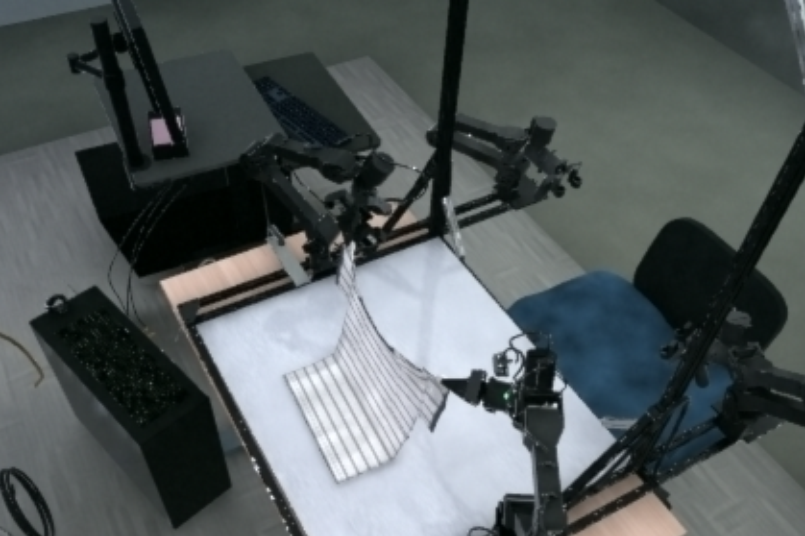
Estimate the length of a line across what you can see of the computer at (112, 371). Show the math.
Actual size ≈ 79.2 cm
Endpoints: (48, 298), (219, 495)
Apparent size = √((219 - 48)² + (495 - 298)²) = 261 px
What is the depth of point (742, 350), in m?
1.672
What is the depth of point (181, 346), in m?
2.898
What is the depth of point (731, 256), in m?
2.112
